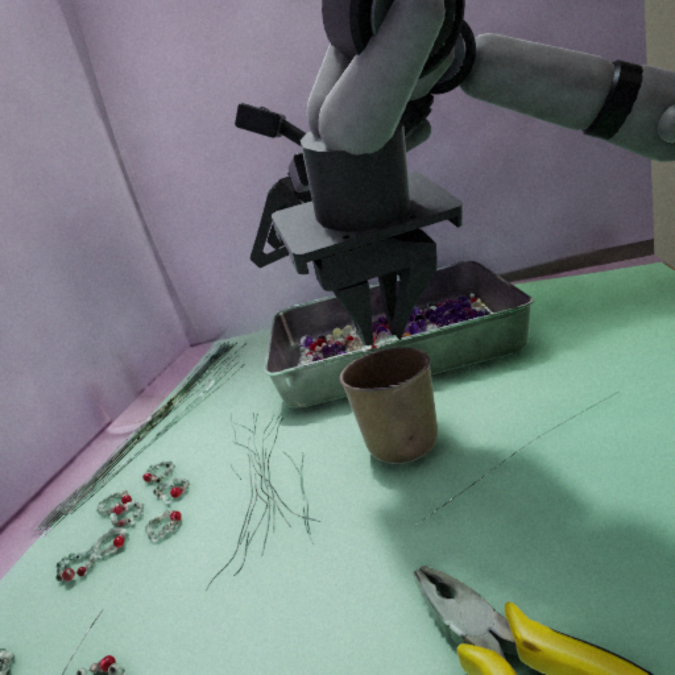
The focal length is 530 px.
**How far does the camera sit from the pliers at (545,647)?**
In camera coordinates, the pliers at (545,647) have a depth of 211 millimetres.

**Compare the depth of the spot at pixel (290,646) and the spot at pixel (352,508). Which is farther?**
When the spot at pixel (290,646) and the spot at pixel (352,508) are compared by camera distance, the farther is the spot at pixel (352,508).

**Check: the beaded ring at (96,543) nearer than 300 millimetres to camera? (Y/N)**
N

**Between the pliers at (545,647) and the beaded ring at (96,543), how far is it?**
The vector from the beaded ring at (96,543) to the pliers at (545,647) has a length of 301 millimetres.

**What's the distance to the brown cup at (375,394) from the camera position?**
In this image, the depth of the brown cup at (375,394) is roughly 347 millimetres.

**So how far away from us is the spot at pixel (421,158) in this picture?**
The picture puts the spot at pixel (421,158) at a depth of 629 millimetres.

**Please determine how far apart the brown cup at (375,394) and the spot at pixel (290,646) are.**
A string stretched from the brown cup at (375,394) to the spot at pixel (290,646) would measure 152 millimetres.

